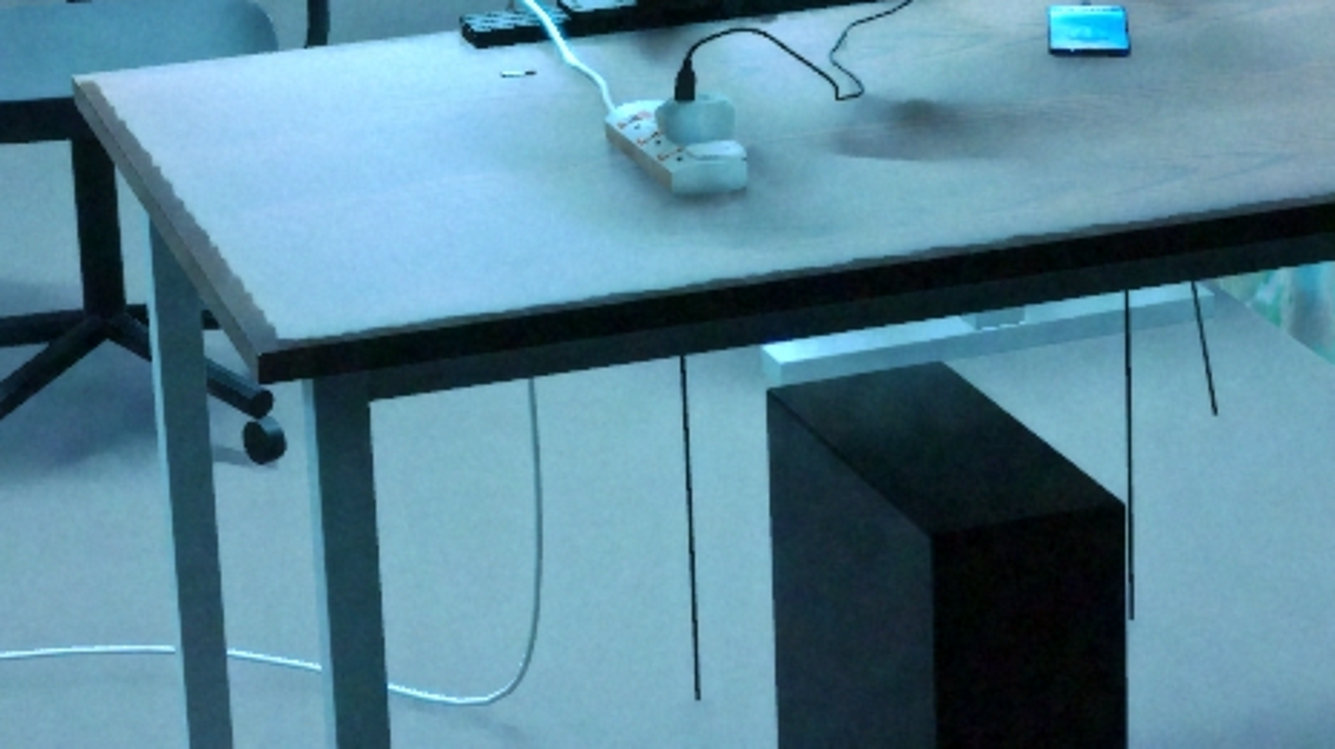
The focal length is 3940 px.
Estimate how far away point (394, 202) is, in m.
3.313
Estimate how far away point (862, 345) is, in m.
5.091
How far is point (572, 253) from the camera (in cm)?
316.3
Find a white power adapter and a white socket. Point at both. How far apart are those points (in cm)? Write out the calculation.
White power adapter: pixel (713, 110), depth ≈ 335.1 cm
White socket: pixel (653, 147), depth ≈ 336.2 cm
Gap across the image ≈ 6.1 cm
Depth gap = 336.2 − 335.1 = 1.1 cm
Total distance = √(gap across the image² + depth gap²) = √(6.1² + 1.1²) = 6.2 cm
